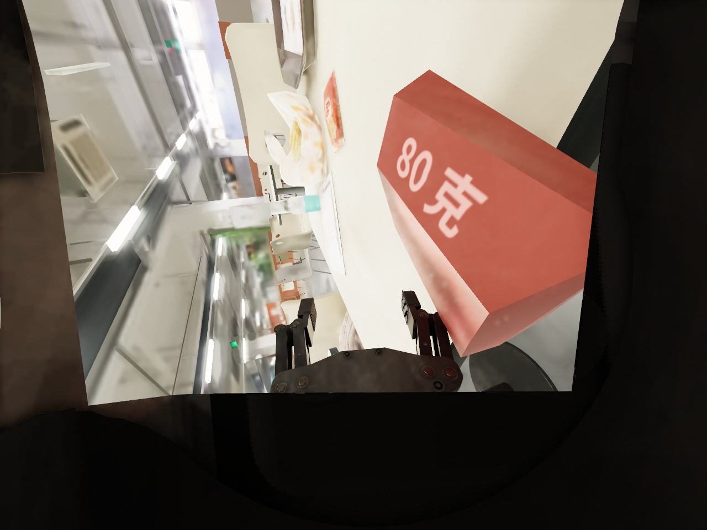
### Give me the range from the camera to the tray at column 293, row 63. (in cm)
47.3

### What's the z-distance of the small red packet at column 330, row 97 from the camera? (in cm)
31.7

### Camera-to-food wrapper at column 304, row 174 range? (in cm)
42.5

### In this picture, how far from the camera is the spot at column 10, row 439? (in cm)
1.0

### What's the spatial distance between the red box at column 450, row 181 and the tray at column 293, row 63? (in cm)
55.1

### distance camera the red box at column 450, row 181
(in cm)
8.7

